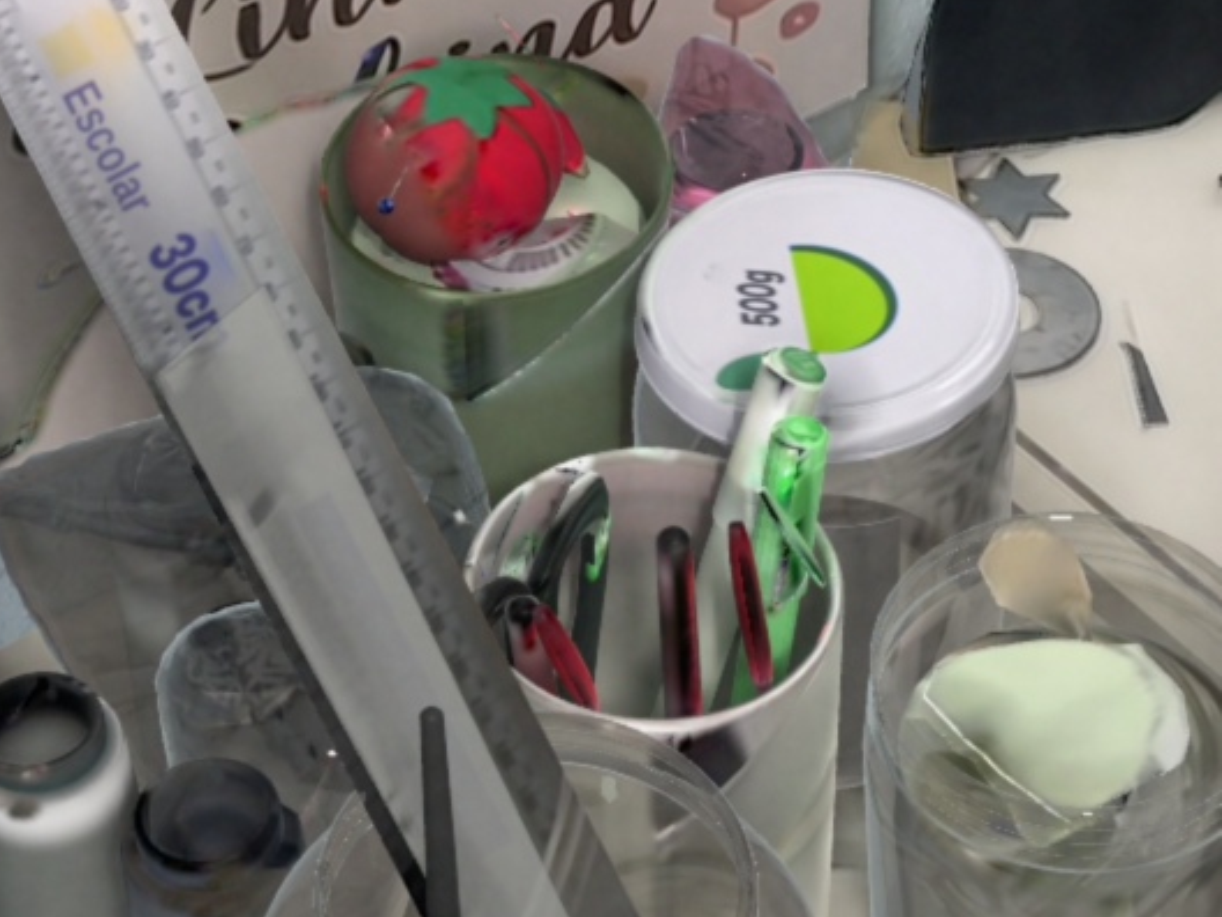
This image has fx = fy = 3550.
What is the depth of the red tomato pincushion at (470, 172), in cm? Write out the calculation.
Physical size ≈ 4.8 cm
Edges: (377, 83), (532, 231)
Apparent size = √((532 - 377)² + (231 - 83)²) = 214 px
Distance from the camera = focal length × physical size / apparent size = 3550 × 4.8 / 214 = 79.6 cm
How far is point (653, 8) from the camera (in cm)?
88.8
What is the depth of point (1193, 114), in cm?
98.0
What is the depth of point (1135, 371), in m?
0.909
